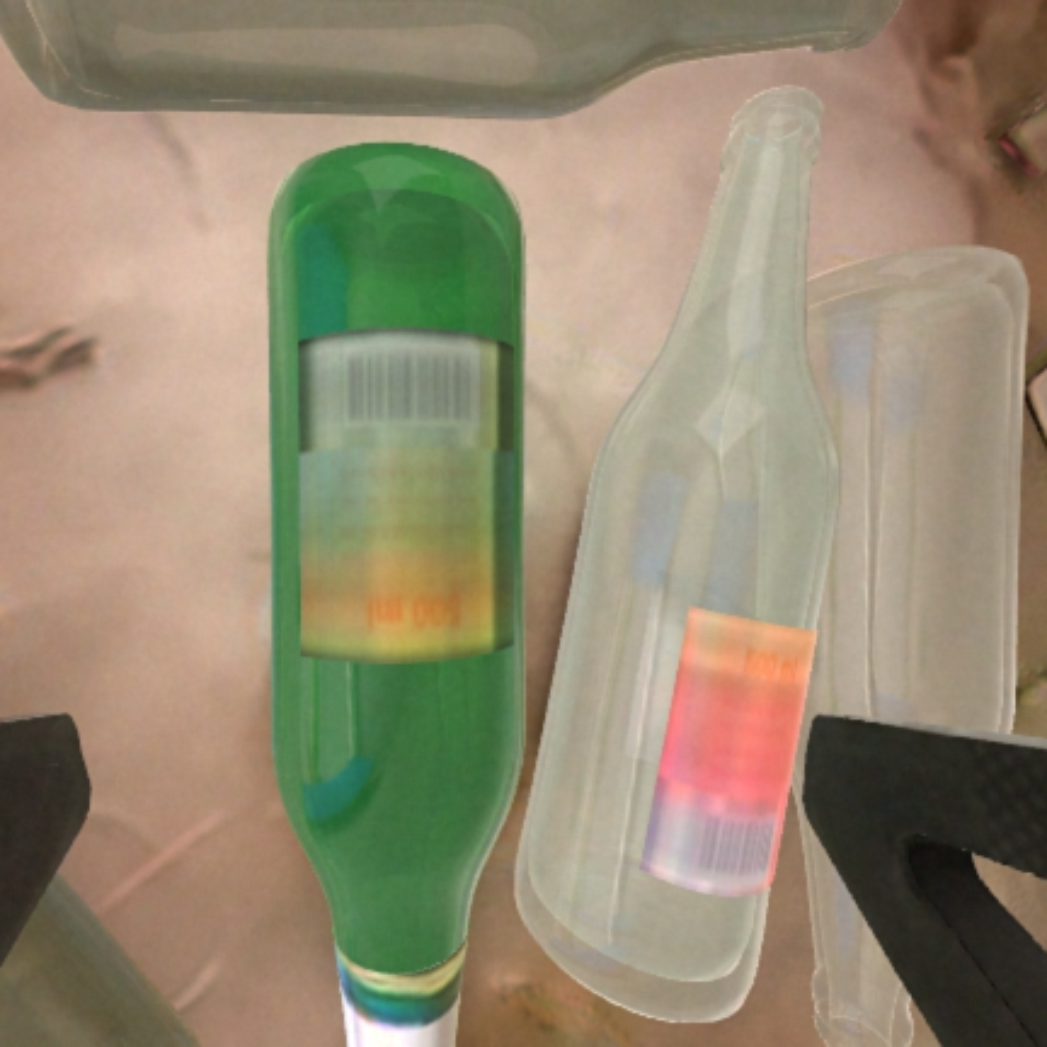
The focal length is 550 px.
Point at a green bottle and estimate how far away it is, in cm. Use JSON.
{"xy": [352, 258], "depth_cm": 12.0}
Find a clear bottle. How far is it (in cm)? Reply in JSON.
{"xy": [745, 544], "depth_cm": 14.3}
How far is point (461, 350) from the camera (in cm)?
12.3
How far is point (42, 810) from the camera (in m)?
0.06
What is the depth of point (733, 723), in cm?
14.1
